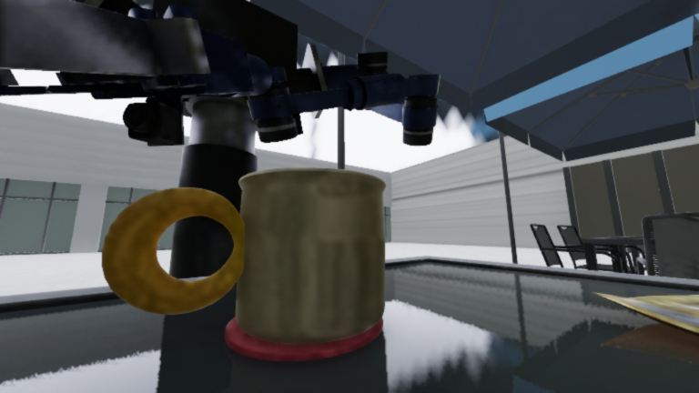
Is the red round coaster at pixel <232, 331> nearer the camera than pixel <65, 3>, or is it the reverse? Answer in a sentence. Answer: Pixel <65, 3> is closer to the camera.
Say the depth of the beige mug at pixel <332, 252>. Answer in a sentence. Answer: It's roughly 4.3 inches from the lens.
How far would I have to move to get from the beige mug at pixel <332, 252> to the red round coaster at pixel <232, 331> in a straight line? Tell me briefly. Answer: Straight line: 2.7 inches.
